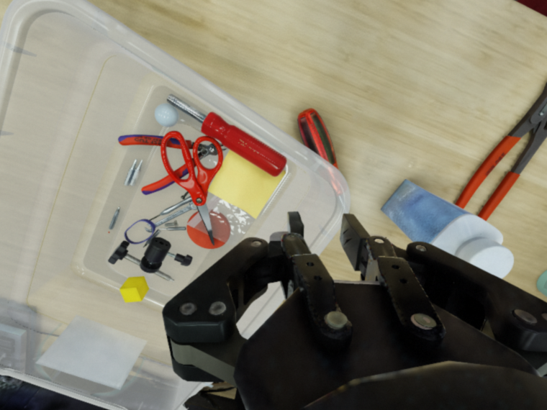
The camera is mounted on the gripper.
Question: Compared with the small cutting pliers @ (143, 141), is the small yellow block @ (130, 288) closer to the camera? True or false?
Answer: False.

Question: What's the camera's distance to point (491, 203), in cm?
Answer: 33.5 cm or so.

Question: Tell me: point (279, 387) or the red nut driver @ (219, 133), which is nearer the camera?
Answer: Pretty sure it's point (279, 387).

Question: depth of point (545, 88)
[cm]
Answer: Looks like 28.6 cm.

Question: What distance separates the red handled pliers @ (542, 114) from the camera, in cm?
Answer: Maybe 28.8 cm.

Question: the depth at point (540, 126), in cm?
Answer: Estimated at 29.8 cm.

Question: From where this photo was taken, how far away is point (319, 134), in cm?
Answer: About 28.1 cm from the camera.

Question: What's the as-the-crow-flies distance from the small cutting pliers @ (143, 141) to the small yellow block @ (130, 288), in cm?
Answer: It's about 22.3 cm.

